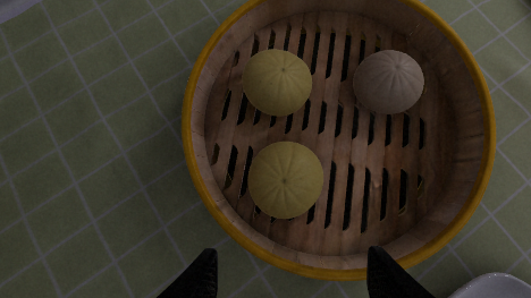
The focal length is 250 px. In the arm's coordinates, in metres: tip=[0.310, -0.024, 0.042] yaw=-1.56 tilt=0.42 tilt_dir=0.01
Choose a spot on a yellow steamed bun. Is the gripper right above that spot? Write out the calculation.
Yellow steamed bun: at (279, 164)
Spot straight below the gripper: (292, 228)
Gap right in the image ~ -0.010 m
Gap up in the image ~ 0.046 m
Image right, in the arm's axes = (cos(yaw), sin(yaw)) = (cos(-1.56), sin(-1.56)) = (0.011, -1.000)
Image up, in the arm's axes = (-sin(yaw), cos(yaw)) = (1.000, 0.011)
Move = gap right * image right + gap up * image up = -0.010 * (0.011, -1.000) + 0.046 * (1.000, 0.011) = (0.046, 0.011) m
Goal = tip + move = (0.310, -0.024) + (0.046, 0.011) = (0.356, -0.013) m
Length of the move = sqrt(0.046**2 + 0.011**2) = 0.047 m
Lined up (within 0.02 m)? 0.047 >= 0.02, so no
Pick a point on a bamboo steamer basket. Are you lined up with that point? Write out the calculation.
Bamboo steamer basket: at (291, 5)
Spot straight below the gripper: (292, 228)
Gap right in the image ~ -0.002 m
Gap up in the image ~ 0.186 m
Image right, in the arm's axes = (cos(yaw), sin(yaw)) = (cos(-1.56), sin(-1.56)) = (0.011, -1.000)
Image up, in the arm's axes = (-sin(yaw), cos(yaw)) = (1.000, 0.011)
Move = gap right * image right + gap up * image up = -0.002 * (0.011, -1.000) + 0.186 * (1.000, 0.011) = (0.186, 0.004) m
Goal = tip + move = (0.310, -0.024) + (0.186, 0.004) = (0.496, -0.020) m
Length of the move = sqrt(0.186**2 + 0.004**2) = 0.186 m
Lined up (within 0.02 m)? 0.186 >= 0.02, so no
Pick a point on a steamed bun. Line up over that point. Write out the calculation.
Steamed bun: at (394, 70)
Spot straight below the gripper: (292, 228)
Gap right in the image ~ 0.072 m
Gap up in the image ~ 0.113 m
Image right, in the arm's axes = (cos(yaw), sin(yaw)) = (cos(-1.56), sin(-1.56)) = (0.011, -1.000)
Image up, in the arm's axes = (-sin(yaw), cos(yaw)) = (1.000, 0.011)
Move = gap right * image right + gap up * image up = 0.072 * (0.011, -1.000) + 0.113 * (1.000, 0.011) = (0.114, -0.071) m
Goal = tip + move = (0.310, -0.024) + (0.114, -0.071) = (0.424, -0.095) m
Length of the move = sqrt(0.114**2 + (-0.071)**2) = 0.134 m
Lined up already (within 0.02 m)? 0.134 >= 0.02, so no
